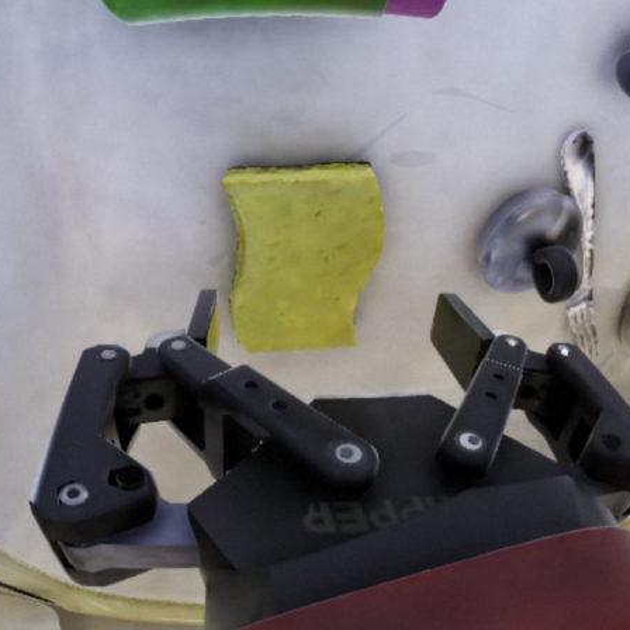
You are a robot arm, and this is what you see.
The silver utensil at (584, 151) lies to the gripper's right.
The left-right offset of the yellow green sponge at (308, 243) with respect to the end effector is 0.3cm left.
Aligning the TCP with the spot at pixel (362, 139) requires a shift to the right.
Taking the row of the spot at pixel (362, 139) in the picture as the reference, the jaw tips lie below it.
